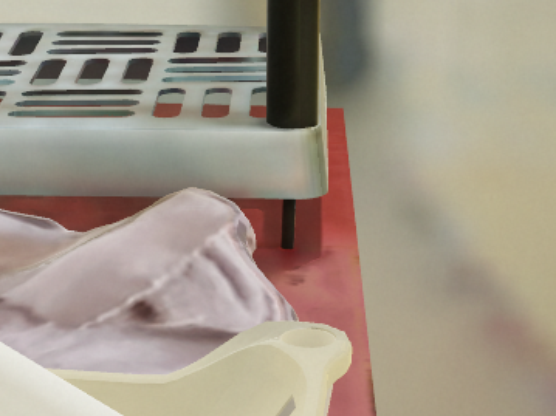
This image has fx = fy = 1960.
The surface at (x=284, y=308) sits 722 mm from the camera.
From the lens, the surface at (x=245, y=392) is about 603 mm away.
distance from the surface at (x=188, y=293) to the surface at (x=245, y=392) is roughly 123 mm
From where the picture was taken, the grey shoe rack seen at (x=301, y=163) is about 810 mm away.
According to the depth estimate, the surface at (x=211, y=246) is 732 mm from the camera.
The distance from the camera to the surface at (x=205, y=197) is 759 mm.
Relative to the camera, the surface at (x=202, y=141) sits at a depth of 806 mm.
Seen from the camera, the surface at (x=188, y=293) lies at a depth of 721 mm.
